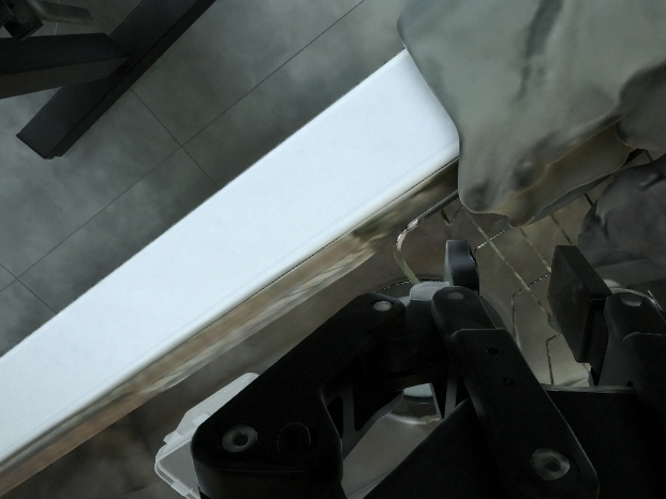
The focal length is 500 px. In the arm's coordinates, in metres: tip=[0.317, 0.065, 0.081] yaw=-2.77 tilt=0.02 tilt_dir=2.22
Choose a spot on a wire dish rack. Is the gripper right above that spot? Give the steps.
Wire dish rack: at (403, 232)
Going straight down, the gripper lands at: (474, 187)
Error right in the picture ≈ -0.036 m
Error up in the picture ≈ -0.032 m
Picture right, in the arm's axes = (cos(yaw), sin(yaw)) = (cos(-2.77), sin(-2.77)) = (-0.932, -0.363)
Picture up, in the arm's axes = (-sin(yaw), cos(yaw)) = (0.363, -0.932)
Move = error right × picture right + error up × picture up = -0.036 × (-0.932, -0.363) + (-0.032) × (0.363, -0.932) = (0.022, 0.043) m
Goal = tip + move = (0.317, 0.065) + (0.022, 0.043) = (0.339, 0.108) m
Distance to move = √(0.022² + 0.043²) = 0.048 m
Lined up (within 0.02 m)? 0.048 ≥ 0.02, so no
